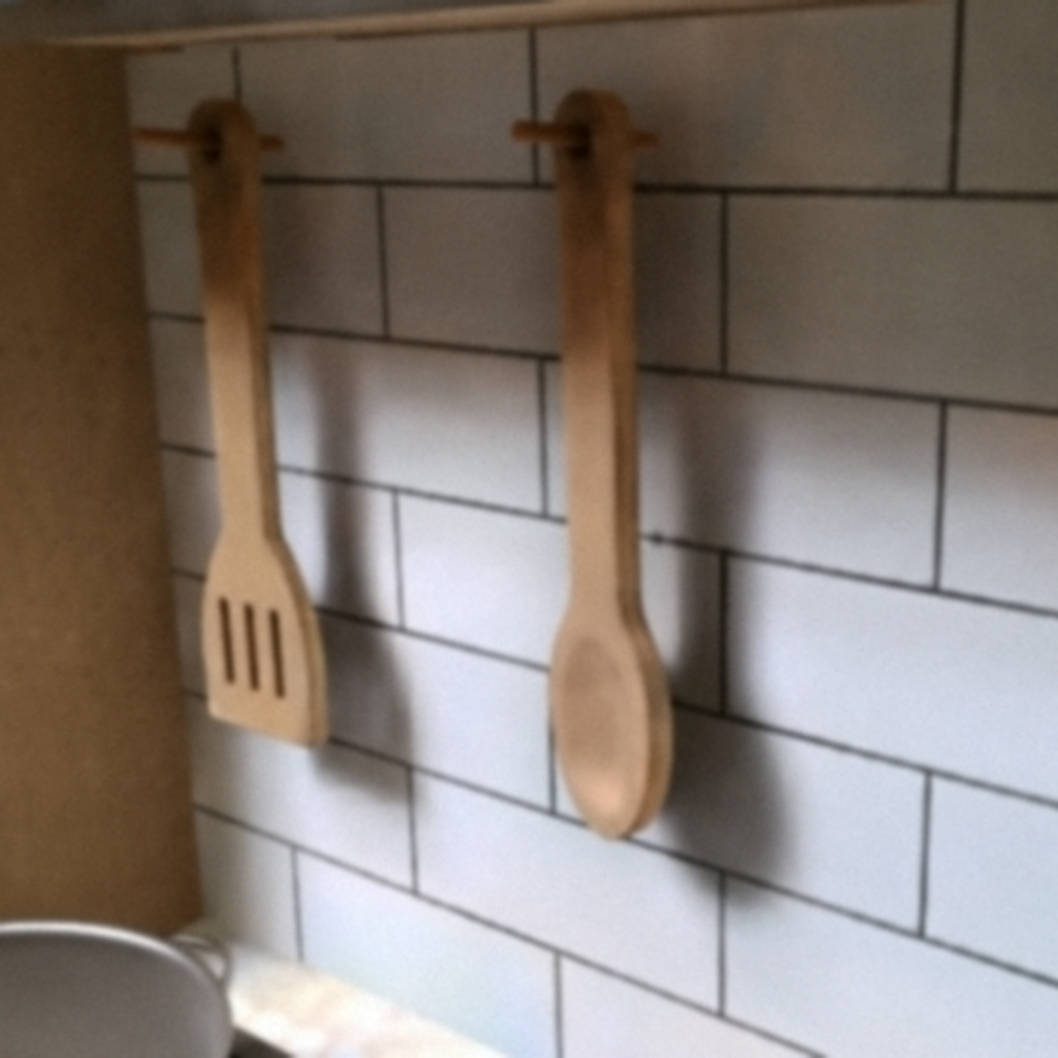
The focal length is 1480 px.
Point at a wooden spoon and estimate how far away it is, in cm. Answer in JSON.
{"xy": [596, 706], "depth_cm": 31.7}
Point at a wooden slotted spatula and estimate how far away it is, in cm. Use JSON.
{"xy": [265, 642], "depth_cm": 37.4}
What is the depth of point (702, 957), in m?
0.342
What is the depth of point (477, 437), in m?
0.349
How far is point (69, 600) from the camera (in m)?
0.408
